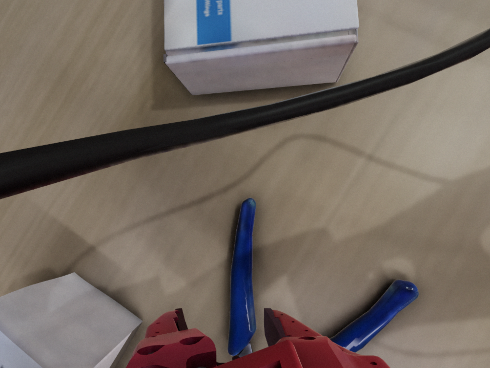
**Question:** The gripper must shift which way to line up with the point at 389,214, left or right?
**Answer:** right

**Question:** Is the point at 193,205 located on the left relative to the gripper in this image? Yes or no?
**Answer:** Yes

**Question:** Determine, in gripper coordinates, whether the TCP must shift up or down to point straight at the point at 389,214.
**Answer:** up

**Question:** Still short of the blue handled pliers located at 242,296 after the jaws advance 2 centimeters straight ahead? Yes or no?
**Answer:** No

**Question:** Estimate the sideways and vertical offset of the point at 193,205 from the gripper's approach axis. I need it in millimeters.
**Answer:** left 31, up 56

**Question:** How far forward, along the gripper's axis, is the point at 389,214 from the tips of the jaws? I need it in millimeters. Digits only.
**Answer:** 7

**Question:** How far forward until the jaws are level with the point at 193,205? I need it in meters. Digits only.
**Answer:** 0.024

